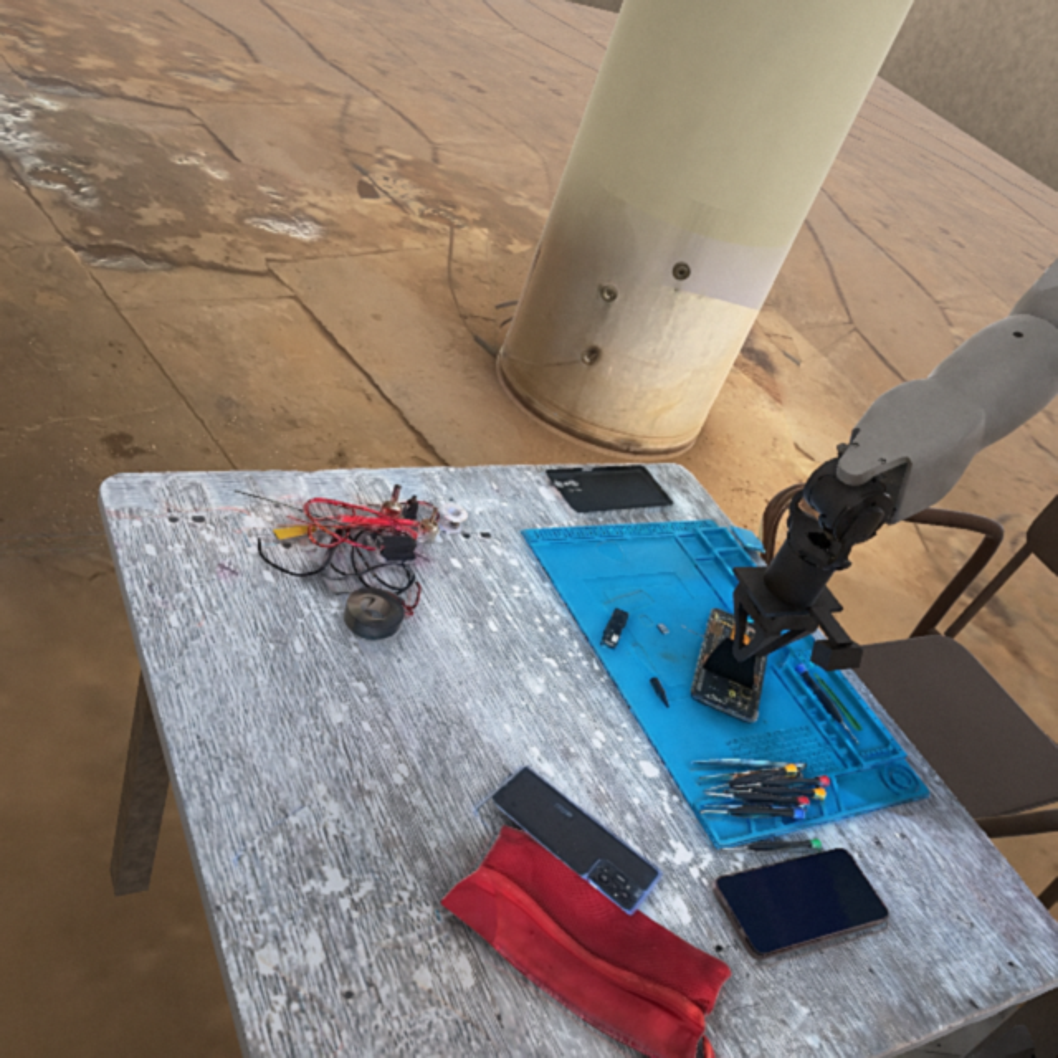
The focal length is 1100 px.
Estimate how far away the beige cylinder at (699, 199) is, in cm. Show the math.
True size ≈ 57.8 cm
Endpoints: (575, 138), (791, 245)
Size in pixels = √((791 − 575)² + (245 − 138)²) = 241 px
Distance from the camera = focal length × true size ÷ size in pixels = 1100 × 57.8 ÷ 241 = 263.8 cm
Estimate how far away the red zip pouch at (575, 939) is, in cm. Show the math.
True size ≈ 22.0 cm
Endpoints: (472, 872), (703, 1023)
Size in pixels = √((703 − 472)² + (1023 − 872)²) = 276 px
Distance from the camera = focal length × true size ÷ size in pixels = 1100 × 22.0 ÷ 276 = 87.7 cm
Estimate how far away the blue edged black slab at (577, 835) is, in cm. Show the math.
True size ≈ 16.1 cm
Endpoints: (509, 780), (649, 894)
Size in pixels = √((649 − 509)² + (894 − 780)²) = 181 px
Distance from the camera = focal length × true size ÷ size in pixels = 1100 × 16.1 ÷ 181 = 97.8 cm
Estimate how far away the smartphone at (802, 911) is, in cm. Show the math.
True size ≈ 8.7 cm
Endpoints: (787, 859), (813, 945)
Size in pixels = √((813 − 787)² + (945 − 859)²) = 90 px
Distance from the camera = focal length × true size ÷ size in pixels = 1100 × 8.7 ÷ 90 = 106.3 cm
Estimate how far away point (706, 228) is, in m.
2.512
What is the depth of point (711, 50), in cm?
230.5
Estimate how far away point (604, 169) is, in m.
2.551
